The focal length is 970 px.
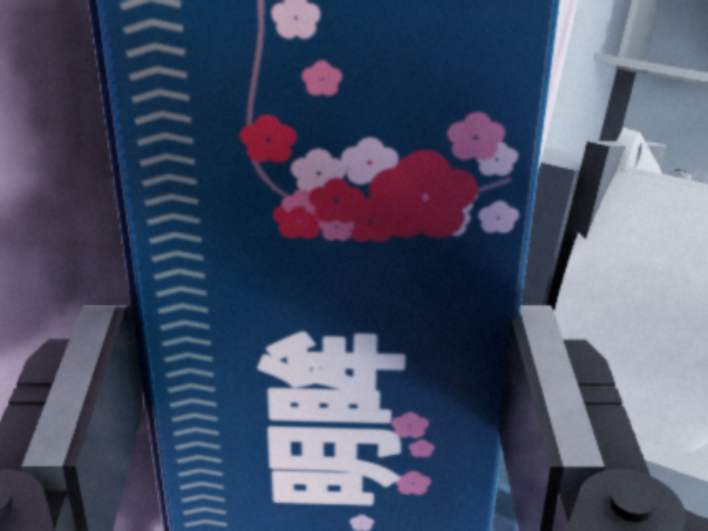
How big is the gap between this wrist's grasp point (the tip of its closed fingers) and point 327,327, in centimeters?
0.9

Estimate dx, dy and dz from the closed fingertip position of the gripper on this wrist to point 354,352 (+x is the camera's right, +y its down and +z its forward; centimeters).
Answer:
(0.6, -0.2, -0.5)

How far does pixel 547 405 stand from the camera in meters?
0.128

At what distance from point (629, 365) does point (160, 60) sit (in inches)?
17.01

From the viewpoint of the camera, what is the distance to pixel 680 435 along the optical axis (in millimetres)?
540

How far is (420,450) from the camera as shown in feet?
0.524

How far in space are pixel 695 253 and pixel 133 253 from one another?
0.421 metres

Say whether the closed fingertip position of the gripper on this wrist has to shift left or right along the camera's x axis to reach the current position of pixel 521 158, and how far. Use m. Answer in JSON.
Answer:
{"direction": "right", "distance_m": 0.028}

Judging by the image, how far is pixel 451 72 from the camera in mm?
123

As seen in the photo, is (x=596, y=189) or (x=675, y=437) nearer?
(x=596, y=189)

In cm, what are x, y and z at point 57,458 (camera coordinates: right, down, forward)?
(-3.6, 2.4, 11.9)

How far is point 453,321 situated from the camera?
0.145 m

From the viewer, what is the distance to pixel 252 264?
14.0 cm

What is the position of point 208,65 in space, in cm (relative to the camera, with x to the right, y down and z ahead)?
(-1.9, -2.5, 12.4)

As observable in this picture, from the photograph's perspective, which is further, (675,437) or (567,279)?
(675,437)

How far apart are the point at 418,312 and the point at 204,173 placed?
0.038 metres

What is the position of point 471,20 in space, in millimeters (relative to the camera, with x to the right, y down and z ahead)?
(14, -30, 120)

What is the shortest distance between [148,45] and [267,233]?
0.101 feet

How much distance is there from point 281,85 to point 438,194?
0.026 metres

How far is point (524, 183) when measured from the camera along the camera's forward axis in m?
0.132

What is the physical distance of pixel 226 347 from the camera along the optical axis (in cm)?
14.9

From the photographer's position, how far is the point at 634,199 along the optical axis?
0.525 m

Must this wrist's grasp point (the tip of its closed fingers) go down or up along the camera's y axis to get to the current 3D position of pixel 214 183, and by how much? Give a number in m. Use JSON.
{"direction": "up", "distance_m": 0.026}

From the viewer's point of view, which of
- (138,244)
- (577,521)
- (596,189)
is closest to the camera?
(577,521)

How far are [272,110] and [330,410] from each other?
0.052 m

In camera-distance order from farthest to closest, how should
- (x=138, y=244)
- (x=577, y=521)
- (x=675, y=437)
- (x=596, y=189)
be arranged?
(x=675, y=437) > (x=596, y=189) > (x=138, y=244) > (x=577, y=521)

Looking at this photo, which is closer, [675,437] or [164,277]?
[164,277]
